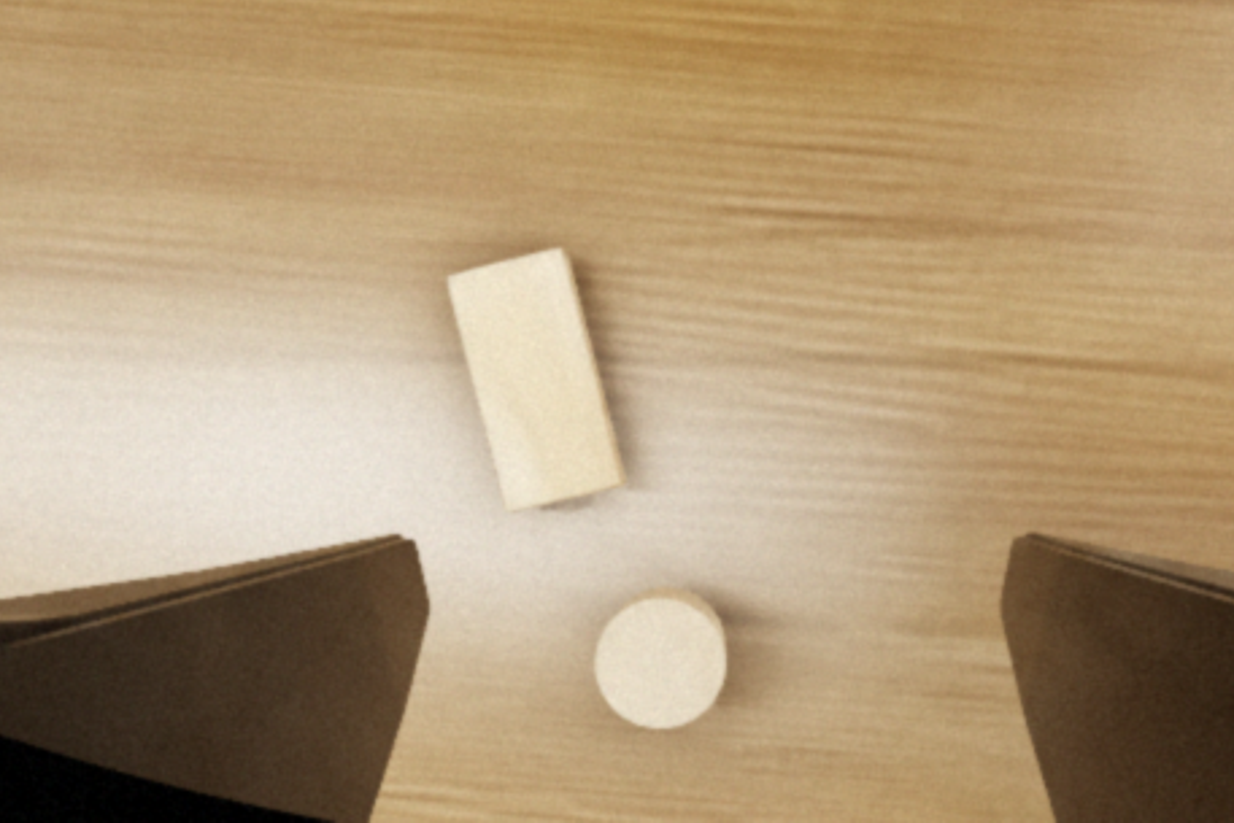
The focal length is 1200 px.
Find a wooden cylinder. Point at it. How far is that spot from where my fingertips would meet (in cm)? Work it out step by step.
Where the fingertips would meet: pixel (714, 568), depth ≈ 13.0 cm
Wooden cylinder: pixel (671, 646), depth ≈ 27.0 cm
Ahead = object depth - fingertip depth = 27.0 - 13.0 = 14.0 cm
Right of the fingertips ≈ -1.2 cm
Down from the fingertips ≈ 4.5 cm
Total distance = sqrt(ahead^2 + right^2 + down^2) = sqrt(14.0^2 + (-1.2)^2 + 4.5^2) = 14.8 cm
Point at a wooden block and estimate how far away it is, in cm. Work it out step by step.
Position in the image: (565, 433)
Opposite edges: (506, 261), (566, 498)
Size in pixels = sqrt((566 - 506)^2 + (498 - 261)^2) = 244 px
Actual size ≈ 6.0 cm
Depth = focal length * actual size / size in pixels = 1200 * 6.0 / 244 = 29.5 cm
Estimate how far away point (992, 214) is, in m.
0.314
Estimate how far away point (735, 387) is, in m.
0.308
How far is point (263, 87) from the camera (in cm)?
31.5
